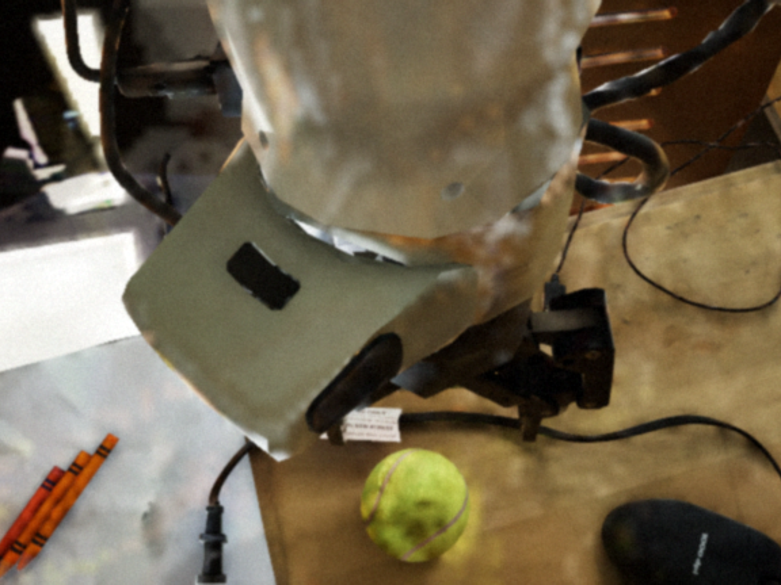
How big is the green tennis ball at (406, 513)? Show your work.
True size ~ 6.1 cm
Edges: (376, 544), (454, 465)
Size in the image = sqrt((454 - 376)**2 + (544 - 465)**2) = 111 px
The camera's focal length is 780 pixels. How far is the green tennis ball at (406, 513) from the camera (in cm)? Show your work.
Distance = focal length * true size / size in the image = 780 * 6.1 / 111 = 42.9 cm
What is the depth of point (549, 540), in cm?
47.6
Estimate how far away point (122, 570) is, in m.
0.47
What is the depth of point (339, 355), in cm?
18.6
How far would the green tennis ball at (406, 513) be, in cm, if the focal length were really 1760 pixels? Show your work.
Distance = focal length * true size / size in the image = 1760 * 6.1 / 111 = 96.7 cm
